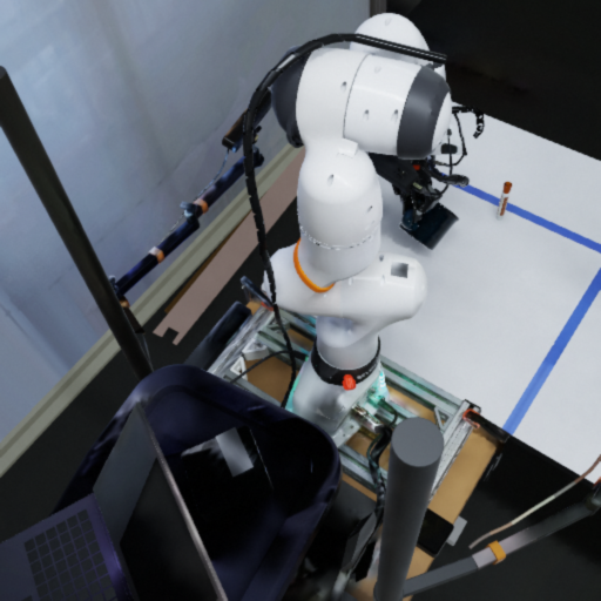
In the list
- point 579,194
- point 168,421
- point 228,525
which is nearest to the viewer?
point 228,525

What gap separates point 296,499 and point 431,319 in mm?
562

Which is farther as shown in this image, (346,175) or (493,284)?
(493,284)

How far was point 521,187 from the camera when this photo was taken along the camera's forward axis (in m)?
1.631

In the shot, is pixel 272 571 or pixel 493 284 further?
pixel 493 284

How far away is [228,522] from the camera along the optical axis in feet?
3.446

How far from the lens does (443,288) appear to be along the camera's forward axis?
1497 millimetres

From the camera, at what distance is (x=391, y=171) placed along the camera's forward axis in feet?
4.149

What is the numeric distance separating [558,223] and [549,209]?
0.145 feet

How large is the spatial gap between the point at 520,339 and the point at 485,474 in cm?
29.2

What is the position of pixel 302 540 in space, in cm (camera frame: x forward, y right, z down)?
(100.2, 0.3, 35.7)

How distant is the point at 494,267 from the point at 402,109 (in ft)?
2.751

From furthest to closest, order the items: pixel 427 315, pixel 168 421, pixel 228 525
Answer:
pixel 427 315, pixel 168 421, pixel 228 525

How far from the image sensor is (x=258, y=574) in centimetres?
98.1

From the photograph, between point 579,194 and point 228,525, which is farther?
point 579,194

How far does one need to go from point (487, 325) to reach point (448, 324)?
0.081 meters

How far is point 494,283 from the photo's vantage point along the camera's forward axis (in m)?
1.492

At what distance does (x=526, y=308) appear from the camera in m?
1.453

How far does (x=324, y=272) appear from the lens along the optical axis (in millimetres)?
933

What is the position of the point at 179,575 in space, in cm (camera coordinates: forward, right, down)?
(88.3, -15.9, 36.1)

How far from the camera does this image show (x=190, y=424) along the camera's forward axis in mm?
1154

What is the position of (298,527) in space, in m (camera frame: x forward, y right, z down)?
(1.011, -0.003, 0.341)

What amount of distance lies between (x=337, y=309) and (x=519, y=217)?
0.749m
